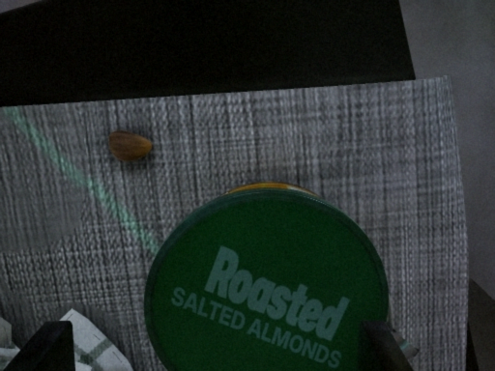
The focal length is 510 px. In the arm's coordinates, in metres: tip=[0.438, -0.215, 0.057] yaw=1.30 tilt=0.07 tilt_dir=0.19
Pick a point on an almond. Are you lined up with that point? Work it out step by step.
Almond: pixel (128, 150)
Going straight down, the gripper lands at: (218, 295)
Offset right in the image ≈ -0.042 m
Offset up in the image ≈ 0.041 m
Image right, in the arm's axes = (cos(yaw), sin(yaw)) = (cos(1.30), sin(1.30)) = (0.267, 0.964)
Image up, in the arm's axes = (-sin(yaw), cos(yaw)) = (-0.964, 0.267)
Move = offset right * image right + offset up * image up = -0.042 * (0.267, 0.964) + 0.041 * (-0.964, 0.267) = (-0.051, -0.030) m
Target = tip + move = (0.438, -0.215) + (-0.051, -0.030) = (0.387, -0.245) m
Distance to move = sqrt((-0.051)^2 + (-0.030)^2) = 0.059 m
Lined up (within 0.02 m)? 0.059 >= 0.02, so no
